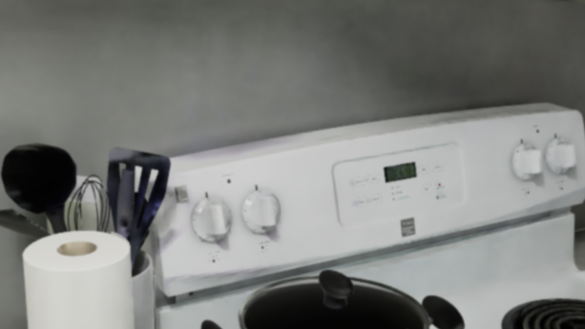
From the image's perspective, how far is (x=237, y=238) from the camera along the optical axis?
117.2 centimetres

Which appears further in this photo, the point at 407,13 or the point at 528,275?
the point at 528,275

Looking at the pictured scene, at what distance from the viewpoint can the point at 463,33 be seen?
1.43 meters

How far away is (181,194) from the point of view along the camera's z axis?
1.13 metres

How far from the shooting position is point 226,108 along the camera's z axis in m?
1.25

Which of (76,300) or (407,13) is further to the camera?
(407,13)

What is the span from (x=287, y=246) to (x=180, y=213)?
161 millimetres

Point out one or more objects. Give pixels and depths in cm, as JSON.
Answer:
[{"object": "black ladle", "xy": [33, 183], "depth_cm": 101.7}, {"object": "slotted spatula", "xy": [123, 207], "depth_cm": 107.0}, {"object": "glass lid", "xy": [386, 323], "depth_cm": 104.9}]

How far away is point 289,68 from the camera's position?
128.0 cm

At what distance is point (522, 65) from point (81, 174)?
29.93 inches

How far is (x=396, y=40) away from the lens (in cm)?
136.3

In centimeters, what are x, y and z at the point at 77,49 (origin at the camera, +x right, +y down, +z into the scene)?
(-26.5, -14.2, 111.8)

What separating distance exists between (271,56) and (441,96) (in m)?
0.32

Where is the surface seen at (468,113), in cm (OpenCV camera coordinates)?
(27.3, -7.8, 142.2)

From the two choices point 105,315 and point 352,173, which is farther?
point 352,173

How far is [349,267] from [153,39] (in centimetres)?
43.0

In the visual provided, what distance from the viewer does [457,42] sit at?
1.43 m

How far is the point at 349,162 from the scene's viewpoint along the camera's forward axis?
126.2 centimetres
